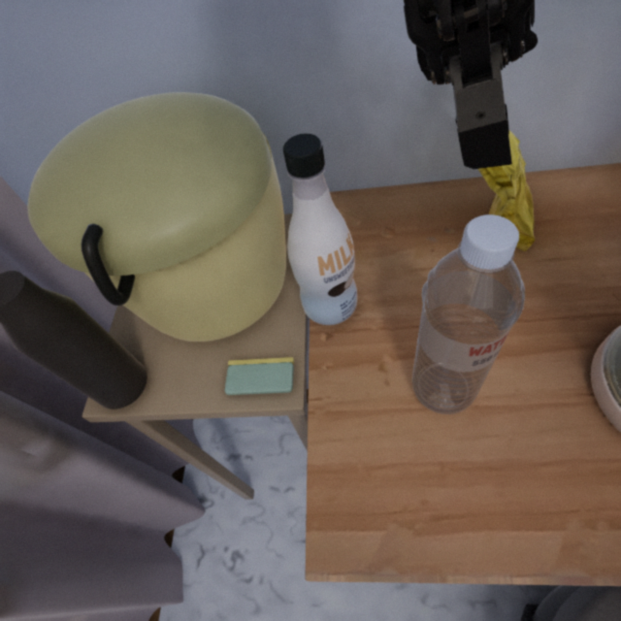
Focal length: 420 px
From the viewpoint of this photo, the surface at (349, 529) is 38 cm away.
From the viewpoint of this photo, the black flask located at (36, 310) is 37 cm away.
From the viewpoint of this photo, the clear plastic bottle located at (478, 297) is 26 cm away.
From the viewpoint of this photo, the surface at (620, 457) is 38 cm away.
From the viewpoint of this photo, the white drink bottle located at (315, 272) is 41 cm away.
From the viewpoint of this photo, the surface at (514, 204) is 47 cm away.
